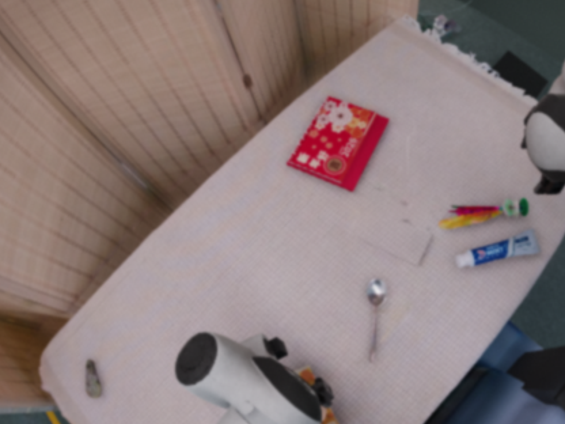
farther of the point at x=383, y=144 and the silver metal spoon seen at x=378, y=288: The point at x=383, y=144
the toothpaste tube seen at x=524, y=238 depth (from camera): 30 in
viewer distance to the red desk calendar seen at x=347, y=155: 36 in
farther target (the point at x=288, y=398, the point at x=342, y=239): The point at x=342, y=239
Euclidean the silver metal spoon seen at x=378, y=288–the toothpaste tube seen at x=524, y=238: 13 in
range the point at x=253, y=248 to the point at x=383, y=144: 15 in
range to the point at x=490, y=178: 33 in
